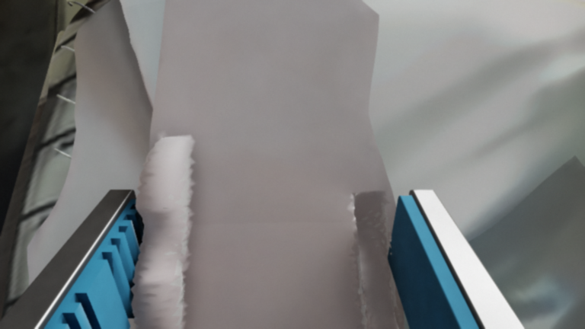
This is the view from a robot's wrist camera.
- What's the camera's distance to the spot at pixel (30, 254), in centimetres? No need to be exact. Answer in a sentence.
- In this image, the depth of the spot at pixel (30, 254) is roughly 12 centimetres.
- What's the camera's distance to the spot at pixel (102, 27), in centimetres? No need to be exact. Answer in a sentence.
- In this image, the depth of the spot at pixel (102, 27) is roughly 14 centimetres.
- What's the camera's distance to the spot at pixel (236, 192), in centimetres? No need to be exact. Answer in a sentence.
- In this image, the depth of the spot at pixel (236, 192) is roughly 9 centimetres.
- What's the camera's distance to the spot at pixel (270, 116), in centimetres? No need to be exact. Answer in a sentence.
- In this image, the depth of the spot at pixel (270, 116) is roughly 10 centimetres.
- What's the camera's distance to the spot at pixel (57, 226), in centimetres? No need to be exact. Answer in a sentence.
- In this image, the depth of the spot at pixel (57, 226) is roughly 12 centimetres.
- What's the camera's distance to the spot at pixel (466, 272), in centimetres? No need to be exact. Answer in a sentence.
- In this image, the depth of the spot at pixel (466, 272) is roughly 6 centimetres.
